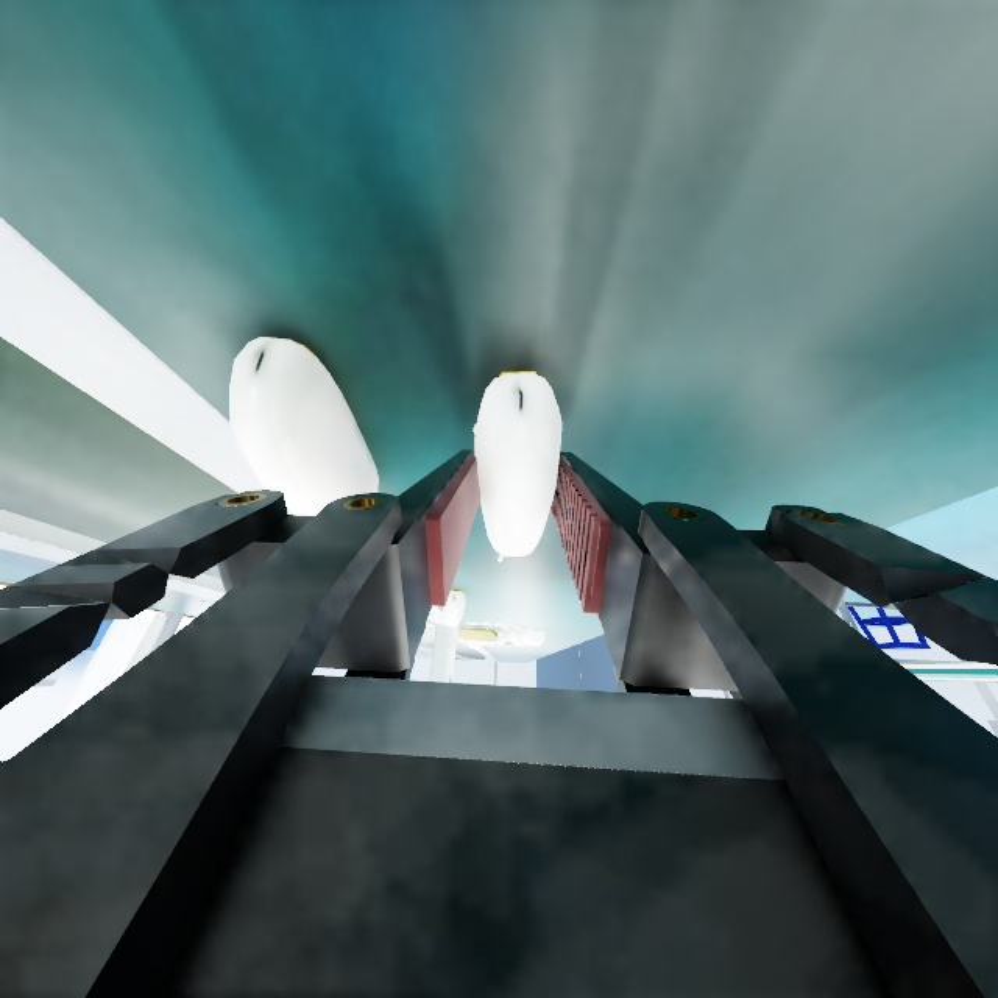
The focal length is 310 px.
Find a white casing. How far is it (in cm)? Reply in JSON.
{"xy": [520, 434], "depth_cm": 9.0}
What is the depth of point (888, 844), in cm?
1.2
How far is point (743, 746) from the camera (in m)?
0.019
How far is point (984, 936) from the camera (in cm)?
1.0
